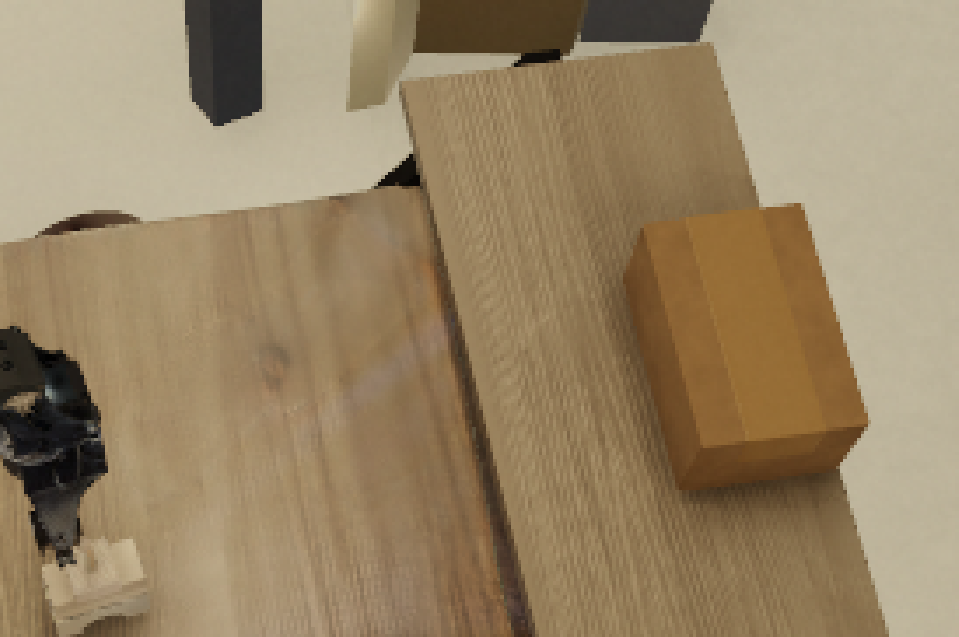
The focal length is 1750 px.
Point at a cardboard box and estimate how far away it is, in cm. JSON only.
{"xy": [708, 334], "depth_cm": 100.4}
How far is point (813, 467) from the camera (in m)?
1.032
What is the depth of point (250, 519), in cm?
117.0
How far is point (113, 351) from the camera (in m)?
1.216
